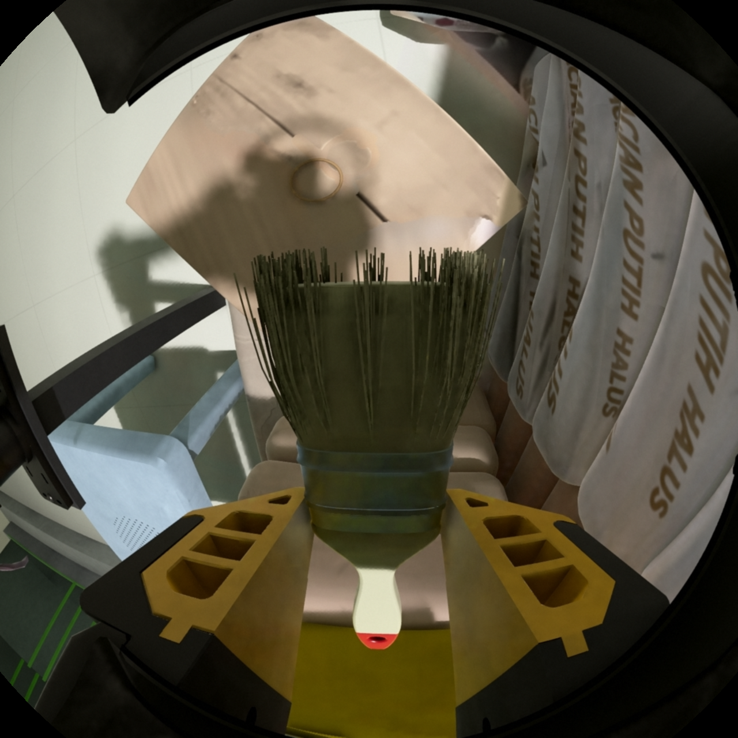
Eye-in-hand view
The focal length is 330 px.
i need the depth for the point at (666,165)
(a) 3.3 cm
(b) 6.8 cm
(c) 1.6 cm
(d) 14.0 cm
(d)
Which is nearest the camera out of the paint brush at (396,425) and the point at (607,422)?
(a) the point at (607,422)
(b) the paint brush at (396,425)
(b)
camera to the point at (278,603) longer than camera to the point at (339,721)?
(a) Yes
(b) No
(b)
Estimate how far from the lens the point at (563,387) is.
(a) 53.4 cm
(b) 13.8 cm
(c) 7.0 cm
(d) 27.1 cm
(d)
the point at (351,485) further from lens than the point at (341,719)
(a) No
(b) Yes
(a)
